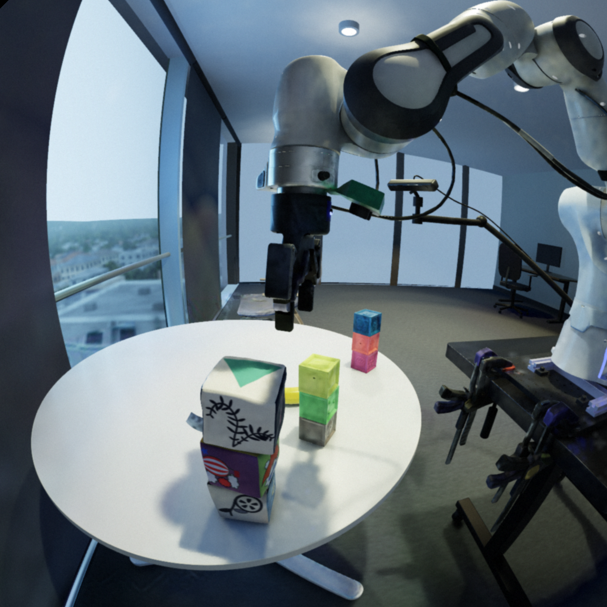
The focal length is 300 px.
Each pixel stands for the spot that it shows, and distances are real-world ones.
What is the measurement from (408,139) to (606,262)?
49.1 centimetres

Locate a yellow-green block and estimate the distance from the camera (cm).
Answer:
(315,379), 48.8 cm

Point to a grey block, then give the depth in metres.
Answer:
(322, 436), 0.510 metres

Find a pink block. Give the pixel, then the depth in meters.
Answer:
[365, 366], 0.793 meters

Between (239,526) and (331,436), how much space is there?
0.846 feet

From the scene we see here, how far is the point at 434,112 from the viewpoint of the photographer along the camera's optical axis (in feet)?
0.726

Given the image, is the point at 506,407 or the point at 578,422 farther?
the point at 506,407

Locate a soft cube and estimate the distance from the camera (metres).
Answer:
[249,416], 0.272 metres

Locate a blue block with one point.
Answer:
(369, 327)

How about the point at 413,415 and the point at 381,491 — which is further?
the point at 413,415

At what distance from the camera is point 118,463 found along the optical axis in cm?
41.8

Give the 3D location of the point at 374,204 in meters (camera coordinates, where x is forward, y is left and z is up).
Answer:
(0.284, -0.070, 0.098)

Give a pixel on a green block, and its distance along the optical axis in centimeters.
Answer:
[313,412], 50.7 centimeters

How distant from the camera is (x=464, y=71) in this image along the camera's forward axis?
21.3cm

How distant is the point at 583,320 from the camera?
40.9cm

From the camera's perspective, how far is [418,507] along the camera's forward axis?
1045 millimetres

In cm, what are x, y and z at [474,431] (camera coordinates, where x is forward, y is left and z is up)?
(152.4, -104.4, -77.6)

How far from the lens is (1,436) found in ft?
1.572

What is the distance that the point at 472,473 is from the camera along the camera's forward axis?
1.200 metres

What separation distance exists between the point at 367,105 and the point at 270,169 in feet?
0.478

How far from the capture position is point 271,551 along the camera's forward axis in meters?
0.297

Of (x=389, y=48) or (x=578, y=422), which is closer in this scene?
(x=389, y=48)

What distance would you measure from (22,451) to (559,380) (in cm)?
144.8
